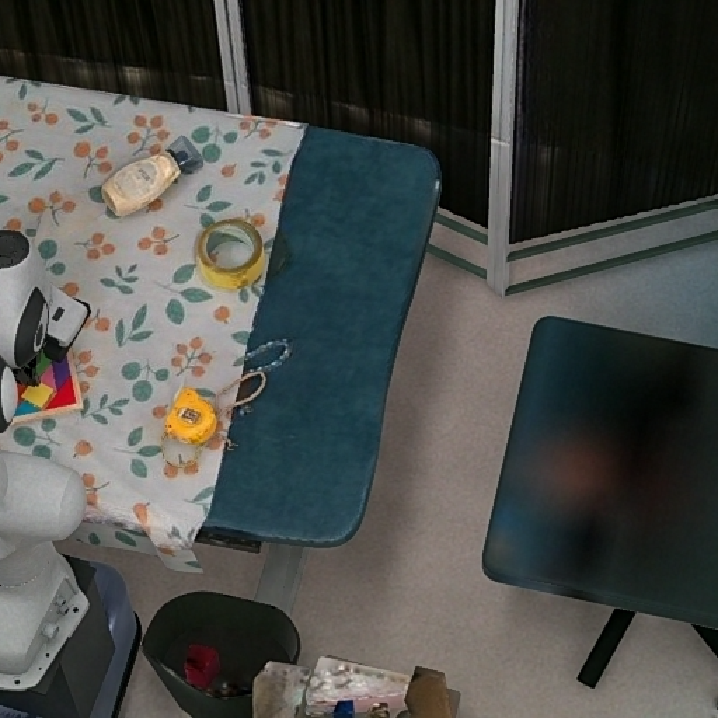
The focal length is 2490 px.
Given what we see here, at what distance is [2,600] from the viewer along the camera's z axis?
345.4 cm

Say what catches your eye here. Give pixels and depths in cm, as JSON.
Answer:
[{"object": "yellow tape measure", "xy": [197, 414], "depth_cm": 365.5}, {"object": "wooden tangram tray", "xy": [37, 415], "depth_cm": 370.6}]

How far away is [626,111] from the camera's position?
4.19 m

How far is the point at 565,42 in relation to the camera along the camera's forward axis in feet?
13.03

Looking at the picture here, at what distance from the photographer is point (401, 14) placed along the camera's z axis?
4074mm

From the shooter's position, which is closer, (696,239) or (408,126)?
(408,126)

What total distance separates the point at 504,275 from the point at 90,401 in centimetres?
109.0

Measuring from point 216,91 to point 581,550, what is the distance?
1.21 meters

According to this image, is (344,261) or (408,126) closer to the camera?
(344,261)

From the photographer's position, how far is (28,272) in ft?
10.98

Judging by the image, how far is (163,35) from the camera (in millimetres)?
4437

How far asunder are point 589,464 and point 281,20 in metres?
0.96

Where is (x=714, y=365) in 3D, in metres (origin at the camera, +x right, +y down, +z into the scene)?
(0.577, 0.010, 4.043)

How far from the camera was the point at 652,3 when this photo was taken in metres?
3.93

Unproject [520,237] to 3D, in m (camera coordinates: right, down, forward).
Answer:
(0.291, -0.218, 4.466)

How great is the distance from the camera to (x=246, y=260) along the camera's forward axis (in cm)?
383.4

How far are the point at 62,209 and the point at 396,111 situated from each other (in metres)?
0.72

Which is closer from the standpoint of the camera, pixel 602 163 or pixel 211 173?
pixel 211 173
